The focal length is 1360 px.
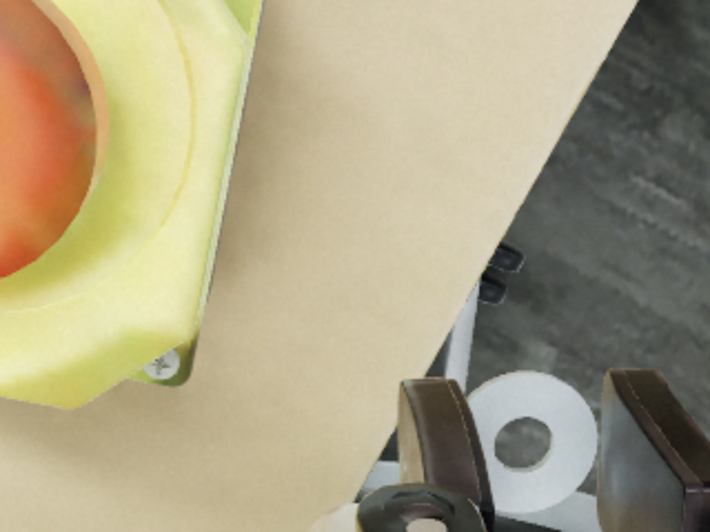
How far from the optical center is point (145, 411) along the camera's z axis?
276 mm

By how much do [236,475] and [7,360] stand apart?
8.8cm

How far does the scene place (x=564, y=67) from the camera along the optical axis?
26.7 centimetres

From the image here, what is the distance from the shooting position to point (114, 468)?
0.915 ft

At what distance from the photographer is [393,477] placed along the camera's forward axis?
0.793 metres

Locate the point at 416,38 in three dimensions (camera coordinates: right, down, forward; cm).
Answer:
(1.2, -4.4, 26.4)

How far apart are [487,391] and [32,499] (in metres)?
0.142

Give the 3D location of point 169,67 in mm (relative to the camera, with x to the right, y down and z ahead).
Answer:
(-26, -28, 193)

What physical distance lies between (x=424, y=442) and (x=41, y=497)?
0.503ft

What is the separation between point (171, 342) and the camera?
0.672 feet

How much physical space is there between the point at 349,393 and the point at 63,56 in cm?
12.8

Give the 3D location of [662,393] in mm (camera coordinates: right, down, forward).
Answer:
(36, 15, 160)

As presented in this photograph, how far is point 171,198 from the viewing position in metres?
0.198

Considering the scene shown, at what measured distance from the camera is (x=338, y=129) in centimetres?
26.7

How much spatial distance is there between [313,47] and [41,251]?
0.339 ft

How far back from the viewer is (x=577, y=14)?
26.5 cm

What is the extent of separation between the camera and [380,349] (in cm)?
27.7
